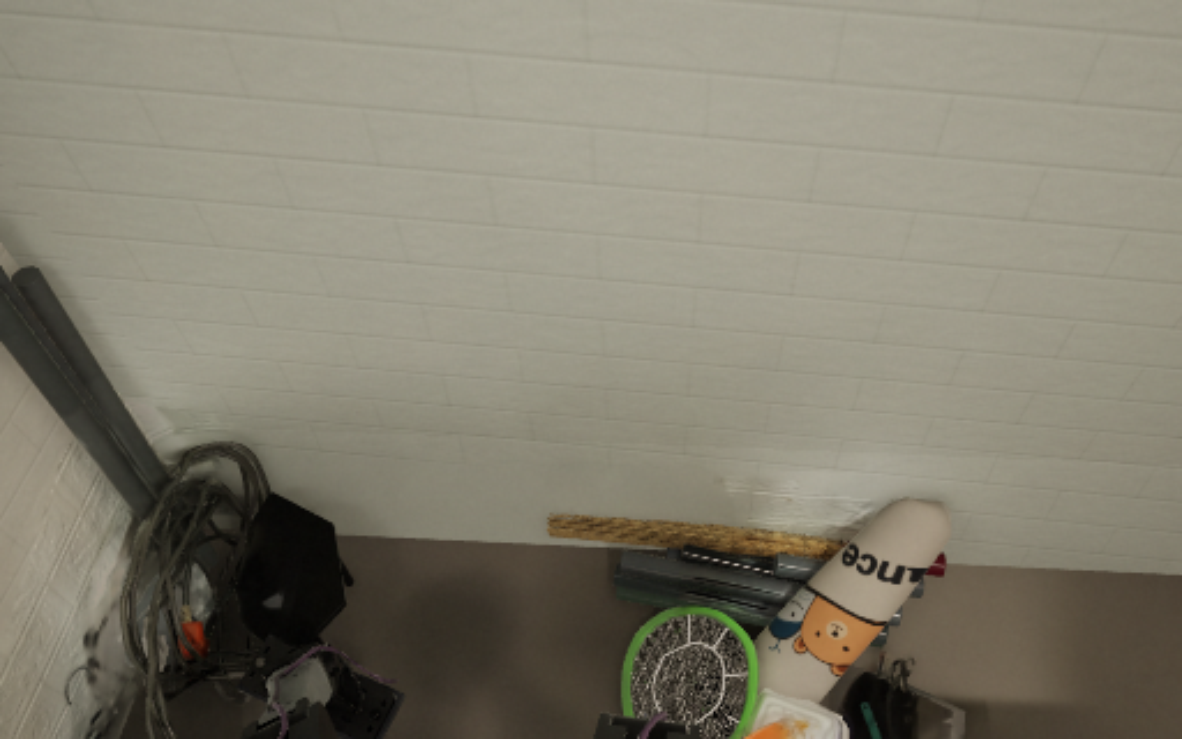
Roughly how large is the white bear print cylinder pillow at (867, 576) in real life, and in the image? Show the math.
True span ≈ 36.2 cm
Endpoints: (771, 689), (932, 501)
Span in pixels = √((932 - 771)² + (689 - 501)²) = 248 px
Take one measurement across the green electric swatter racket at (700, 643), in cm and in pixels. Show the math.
True span ≈ 15.4 cm
Endpoints: (682, 708), (711, 608)
Span in pixels = √((711 - 682)² + (708 - 608)²) = 104 px
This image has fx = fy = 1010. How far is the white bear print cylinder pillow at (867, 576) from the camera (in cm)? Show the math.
Distance = focal length · true span / span in pixels = 1010 · 36.2 / 248 = 147.4 cm
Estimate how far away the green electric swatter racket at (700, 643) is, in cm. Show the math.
Distance = focal length · true span / span in pixels = 1010 · 15.4 / 104 = 149.6 cm
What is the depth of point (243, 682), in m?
1.331
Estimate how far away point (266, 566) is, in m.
1.502
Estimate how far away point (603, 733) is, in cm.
86.8
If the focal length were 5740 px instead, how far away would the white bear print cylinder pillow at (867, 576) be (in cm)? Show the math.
Distance = focal length · true span / span in pixels = 5740 · 36.2 / 248 = 837.9 cm
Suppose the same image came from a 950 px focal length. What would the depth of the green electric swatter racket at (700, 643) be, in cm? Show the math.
Distance = focal length · true span / span in pixels = 950 · 15.4 / 104 = 140.7 cm
